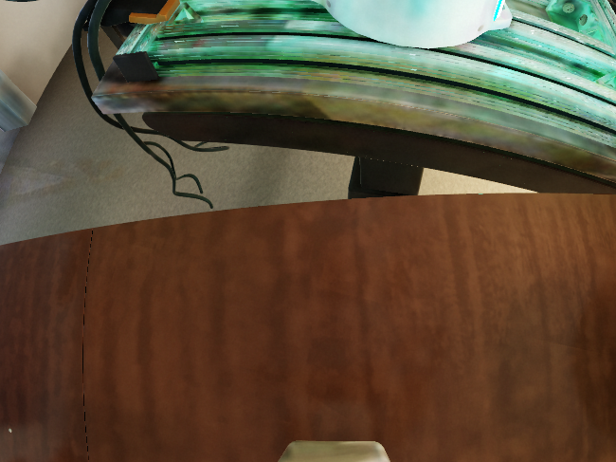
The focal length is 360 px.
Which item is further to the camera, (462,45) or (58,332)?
(462,45)

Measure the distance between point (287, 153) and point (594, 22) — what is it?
969mm

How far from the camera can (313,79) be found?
0.290 meters

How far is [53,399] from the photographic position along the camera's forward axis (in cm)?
20.7

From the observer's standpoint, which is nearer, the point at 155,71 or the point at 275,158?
the point at 155,71

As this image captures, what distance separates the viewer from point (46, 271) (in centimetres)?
24.5

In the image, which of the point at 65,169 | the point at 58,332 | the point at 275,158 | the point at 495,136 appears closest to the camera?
the point at 58,332

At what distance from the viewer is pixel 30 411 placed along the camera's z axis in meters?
0.205

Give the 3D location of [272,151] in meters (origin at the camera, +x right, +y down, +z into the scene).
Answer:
(-0.117, -0.260, 1.172)

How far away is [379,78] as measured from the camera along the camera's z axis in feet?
0.889

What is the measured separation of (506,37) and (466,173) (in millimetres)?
147

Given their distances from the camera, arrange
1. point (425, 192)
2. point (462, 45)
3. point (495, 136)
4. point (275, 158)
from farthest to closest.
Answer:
point (275, 158) > point (425, 192) > point (495, 136) > point (462, 45)

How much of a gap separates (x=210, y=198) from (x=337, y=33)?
0.932 meters

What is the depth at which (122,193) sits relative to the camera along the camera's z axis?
1.188 meters

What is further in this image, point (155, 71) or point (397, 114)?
point (155, 71)

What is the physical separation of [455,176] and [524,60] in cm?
88.7

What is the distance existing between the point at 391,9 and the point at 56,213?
1.433 m

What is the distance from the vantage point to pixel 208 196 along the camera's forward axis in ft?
3.728

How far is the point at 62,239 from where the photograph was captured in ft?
0.831

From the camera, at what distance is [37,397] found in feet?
0.684

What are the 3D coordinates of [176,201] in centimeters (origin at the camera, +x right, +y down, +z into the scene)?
(-43.0, -10.2, 114.5)

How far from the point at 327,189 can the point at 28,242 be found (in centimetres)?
90.5

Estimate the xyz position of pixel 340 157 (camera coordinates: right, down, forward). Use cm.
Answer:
(10.1, -23.5, 113.8)
